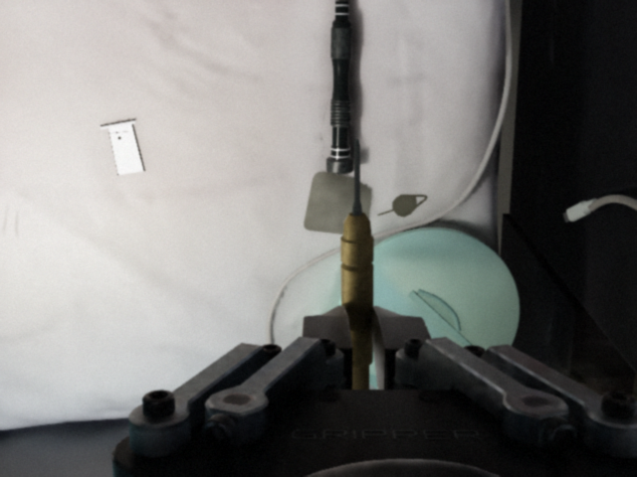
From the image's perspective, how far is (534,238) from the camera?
61.6 cm

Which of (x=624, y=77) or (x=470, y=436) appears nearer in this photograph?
(x=470, y=436)

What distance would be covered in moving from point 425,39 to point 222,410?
1.102 ft

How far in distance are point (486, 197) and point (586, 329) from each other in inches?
5.33

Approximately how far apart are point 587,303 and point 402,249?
14.9cm

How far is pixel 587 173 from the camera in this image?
1.580 feet

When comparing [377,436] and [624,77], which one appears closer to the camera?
[377,436]

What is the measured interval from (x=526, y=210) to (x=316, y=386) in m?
0.530

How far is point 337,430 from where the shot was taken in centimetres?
12.4

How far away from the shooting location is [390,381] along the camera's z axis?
0.173 metres

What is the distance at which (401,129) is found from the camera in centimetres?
42.8

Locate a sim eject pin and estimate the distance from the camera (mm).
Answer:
[407, 207], 444 mm

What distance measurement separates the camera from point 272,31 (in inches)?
16.16

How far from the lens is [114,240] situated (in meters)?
0.456

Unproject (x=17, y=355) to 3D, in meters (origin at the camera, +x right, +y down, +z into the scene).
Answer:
(-0.209, 0.081, 0.486)

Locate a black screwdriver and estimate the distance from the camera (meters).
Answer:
(346,163), 0.420 meters

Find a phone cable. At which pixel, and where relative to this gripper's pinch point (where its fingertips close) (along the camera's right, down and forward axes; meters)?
[594,203], offset (0.154, -0.046, 0.188)

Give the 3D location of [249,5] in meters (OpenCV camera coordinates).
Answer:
(-0.040, -0.135, 0.406)

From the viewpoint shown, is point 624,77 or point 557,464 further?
point 624,77

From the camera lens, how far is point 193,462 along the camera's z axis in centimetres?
11.4

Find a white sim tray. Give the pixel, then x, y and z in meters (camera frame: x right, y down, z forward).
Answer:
(125, 147), at (-0.119, -0.056, 0.434)
